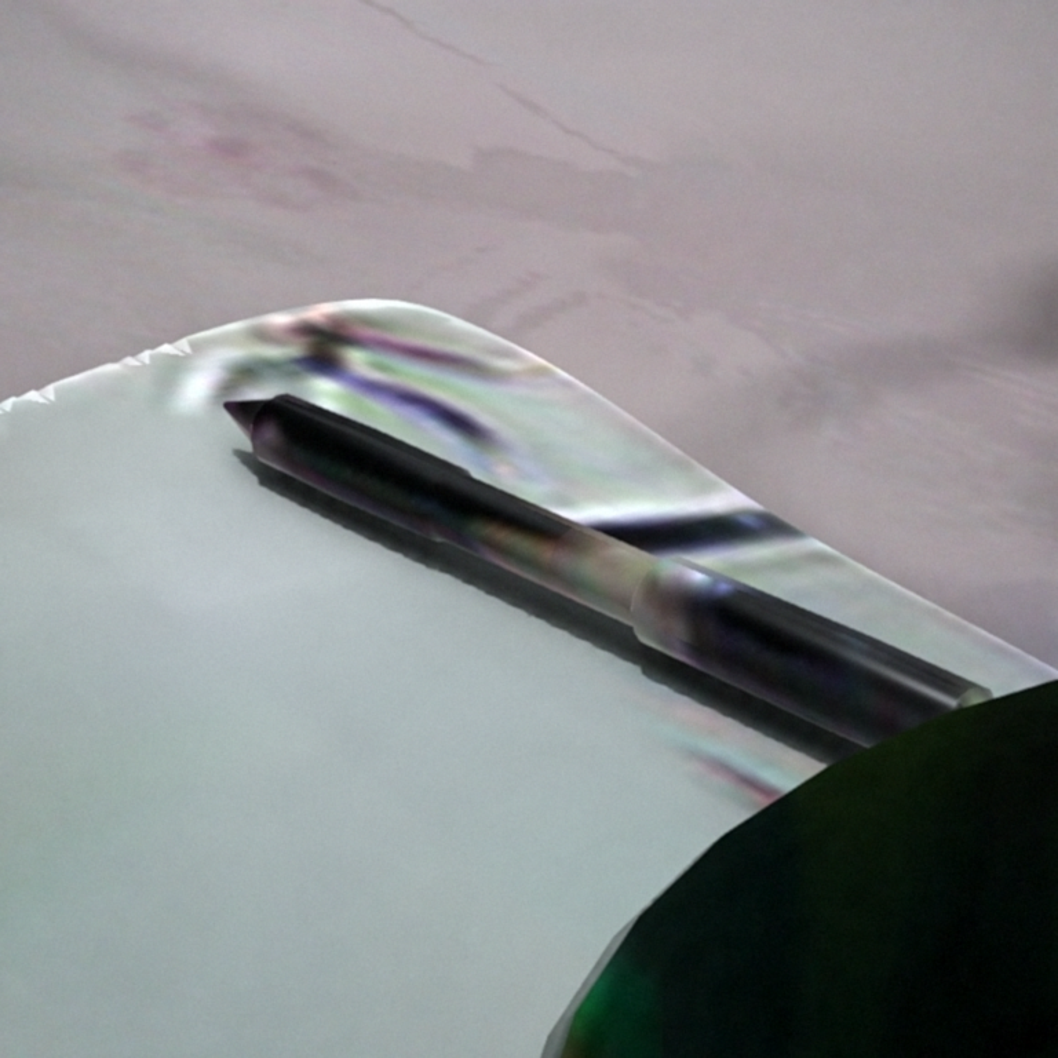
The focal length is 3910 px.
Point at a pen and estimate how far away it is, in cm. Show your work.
Pixel: (513, 525)
Endpoints: (419, 534), (451, 462)
Size in the image = sqrt((451 - 419)^2 + (534 - 462)^2) = 79 px
Actual size ≈ 1.1 cm
Depth = focal length * actual size / size in the image = 3910 * 1.1 / 79 = 54.4 cm
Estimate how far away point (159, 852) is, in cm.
47.4
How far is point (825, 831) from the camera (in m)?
0.284
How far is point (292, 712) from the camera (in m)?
0.508
